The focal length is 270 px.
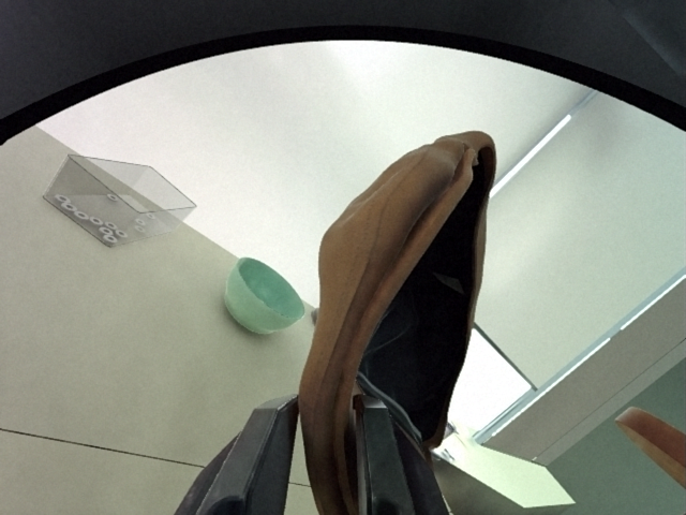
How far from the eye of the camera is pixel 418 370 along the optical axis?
27.3 cm

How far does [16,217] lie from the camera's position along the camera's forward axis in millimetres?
260

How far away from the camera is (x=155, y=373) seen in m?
0.245

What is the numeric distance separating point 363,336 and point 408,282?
0.761 ft

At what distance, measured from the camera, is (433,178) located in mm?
85

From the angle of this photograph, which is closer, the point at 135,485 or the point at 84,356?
the point at 135,485

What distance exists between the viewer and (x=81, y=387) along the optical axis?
0.643 ft

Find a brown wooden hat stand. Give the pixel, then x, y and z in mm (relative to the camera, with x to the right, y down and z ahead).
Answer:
[665,450], at (145, 87, 123)

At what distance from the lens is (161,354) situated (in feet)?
0.864

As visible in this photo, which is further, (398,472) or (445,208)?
(445,208)

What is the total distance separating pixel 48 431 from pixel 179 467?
0.084m

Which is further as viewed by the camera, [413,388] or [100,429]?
[413,388]

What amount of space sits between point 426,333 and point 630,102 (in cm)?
30.0

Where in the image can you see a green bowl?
(262, 283)

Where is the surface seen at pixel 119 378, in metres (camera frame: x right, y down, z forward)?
(-0.179, 0.097, 0.219)

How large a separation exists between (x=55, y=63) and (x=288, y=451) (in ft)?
0.295

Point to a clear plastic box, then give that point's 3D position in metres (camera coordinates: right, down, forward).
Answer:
[101,200], at (-0.266, -0.063, 0.301)

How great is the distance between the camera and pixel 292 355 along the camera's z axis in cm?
43.4

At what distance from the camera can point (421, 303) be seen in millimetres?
296

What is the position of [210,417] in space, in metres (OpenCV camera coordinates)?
(-0.121, 0.147, 0.251)
